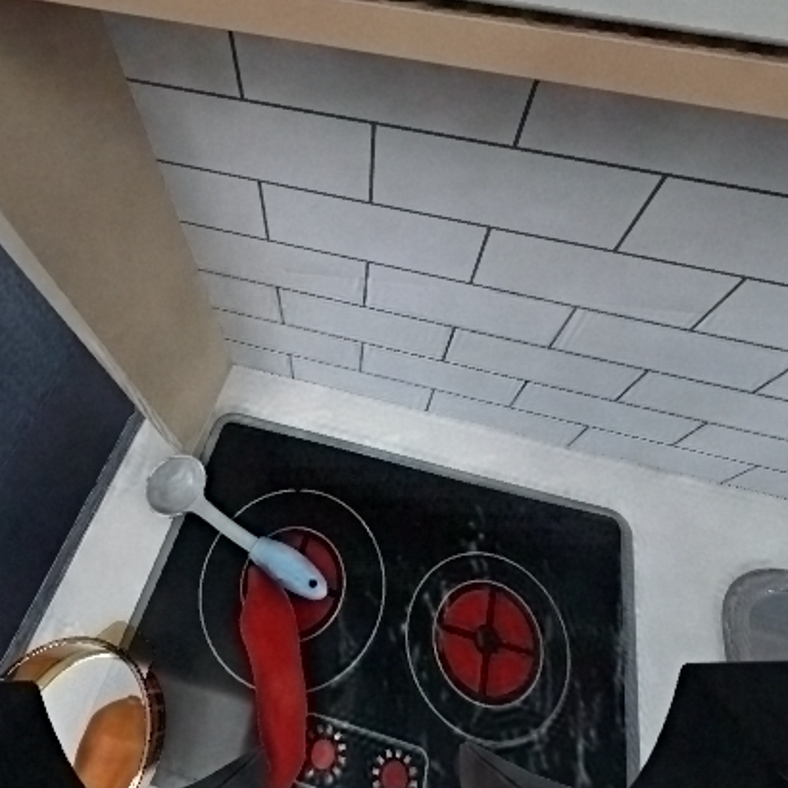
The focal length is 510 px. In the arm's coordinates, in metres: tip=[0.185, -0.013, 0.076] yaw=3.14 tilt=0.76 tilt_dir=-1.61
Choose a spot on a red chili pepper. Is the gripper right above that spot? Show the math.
Red chili pepper: pixel (275, 650)
Going straight down, the gripper lands at: (353, 708)
Error right in the picture ≈ -0.040 m
Error up in the picture ≈ 0.026 m
Picture right, in the arm's axes = (cos(yaw), sin(yaw)) = (cos(3.14), sin(3.14)) = (-1.000, 0.002)
Picture up, in the arm's axes = (-sin(yaw), cos(yaw)) = (-0.002, -1.000)
Move = error right * picture right + error up * picture up = -0.040 * (-1.000, 0.002) + 0.026 * (-0.002, -1.000) = (0.040, -0.026) m
Target = tip + move = (0.185, -0.013) + (0.040, -0.026) = (0.225, -0.039) m
Length of the move = sqrt(0.040^2 + (-0.026)^2) = 0.048 m
Lined up (within 0.02 m)? 0.048 >= 0.02, so no
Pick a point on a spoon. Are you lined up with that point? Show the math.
Spoon: pixel (187, 483)
Going straight down, the gripper lands at: (353, 708)
Error right in the picture ≈ -0.104 m
Error up in the picture ≈ 0.119 m
Picture right, in the arm's axes = (cos(yaw), sin(yaw)) = (cos(3.14), sin(3.14)) = (-1.000, 0.002)
Picture up, in the arm's axes = (-sin(yaw), cos(yaw)) = (-0.002, -1.000)
Move = error right * picture right + error up * picture up = -0.104 * (-1.000, 0.002) + 0.119 * (-0.002, -1.000) = (0.104, -0.119) m
Target = tip + move = (0.185, -0.013) + (0.104, -0.119) = (0.289, -0.132) m
Length of the move = sqrt(0.104^2 + (-0.119)^2) = 0.158 m
Lined up (within 0.02 m)? 0.158 >= 0.02, so no
